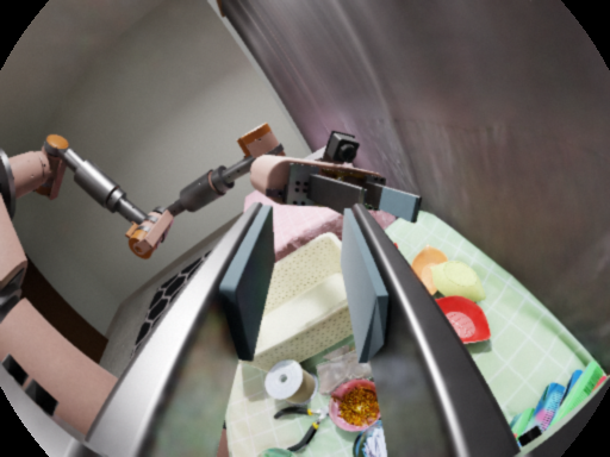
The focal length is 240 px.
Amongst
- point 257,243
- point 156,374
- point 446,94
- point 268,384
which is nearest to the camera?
point 156,374

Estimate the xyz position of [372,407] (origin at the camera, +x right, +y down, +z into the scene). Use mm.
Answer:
(93, 248, 252)

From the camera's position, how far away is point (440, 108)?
0.869ft

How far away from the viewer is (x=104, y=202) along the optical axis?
0.395 m

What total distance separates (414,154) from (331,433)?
51.3 centimetres

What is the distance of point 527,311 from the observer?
0.221 metres

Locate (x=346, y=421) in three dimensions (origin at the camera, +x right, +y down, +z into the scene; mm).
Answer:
(58, 275, 254)

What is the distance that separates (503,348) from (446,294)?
132 millimetres

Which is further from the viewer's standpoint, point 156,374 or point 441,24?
point 441,24

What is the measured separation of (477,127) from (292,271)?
0.439 m

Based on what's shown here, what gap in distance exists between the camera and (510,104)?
14.9 centimetres

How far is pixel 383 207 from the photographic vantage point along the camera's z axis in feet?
0.692

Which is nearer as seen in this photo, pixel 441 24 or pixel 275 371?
pixel 441 24

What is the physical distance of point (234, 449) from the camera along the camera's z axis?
281 mm

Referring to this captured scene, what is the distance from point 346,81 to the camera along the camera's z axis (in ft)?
1.602

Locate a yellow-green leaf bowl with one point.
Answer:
(452, 279)

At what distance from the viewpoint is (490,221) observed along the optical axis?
28.9 centimetres

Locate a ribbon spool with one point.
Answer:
(293, 388)

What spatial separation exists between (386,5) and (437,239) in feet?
1.420
